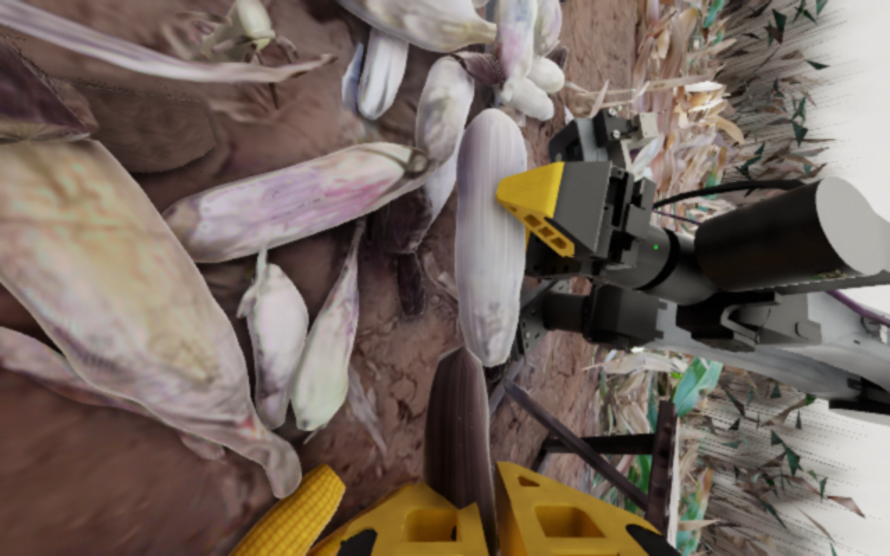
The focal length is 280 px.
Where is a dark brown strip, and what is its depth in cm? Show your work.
Pixel: (465, 401)
Endpoints: (423, 455), (489, 449)
Apparent span = sqrt((489 - 423)**2 + (455 - 449)**2) = 66 px
Physical span ~ 1.6 cm
Distance from the camera = focal length * physical span / apparent span = 280 * 1.6 / 66 = 6.8 cm
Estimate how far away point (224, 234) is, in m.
0.190
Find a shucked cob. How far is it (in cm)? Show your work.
Pixel: (287, 519)
Endpoints: (273, 505), (312, 544)
Apparent span = sqrt((312 - 273)**2 + (544 - 505)**2) = 55 px
Physical span ~ 4.8 cm
Distance from the camera = focal length * physical span / apparent span = 280 * 4.8 / 55 = 24.4 cm
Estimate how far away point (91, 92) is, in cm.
15.1
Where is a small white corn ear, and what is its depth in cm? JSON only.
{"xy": [269, 299], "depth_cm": 21.0}
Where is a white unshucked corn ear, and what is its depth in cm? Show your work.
Pixel: (497, 250)
Endpoints: (488, 366), (492, 108)
Apparent span = sqrt((492 - 488)**2 + (366 - 108)**2) = 258 px
Physical span ~ 18.1 cm
Distance from the camera = focal length * physical span / apparent span = 280 * 18.1 / 258 = 19.6 cm
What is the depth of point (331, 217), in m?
0.235
